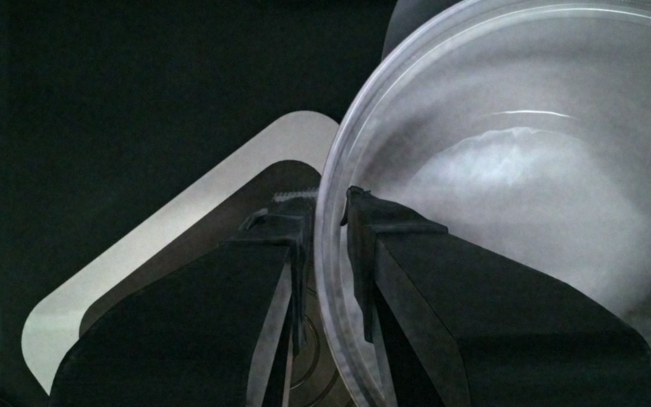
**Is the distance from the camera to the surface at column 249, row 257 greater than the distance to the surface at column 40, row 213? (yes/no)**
No

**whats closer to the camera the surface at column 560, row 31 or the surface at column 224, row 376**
surface at column 224, row 376

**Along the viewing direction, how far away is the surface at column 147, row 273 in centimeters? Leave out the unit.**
28.4

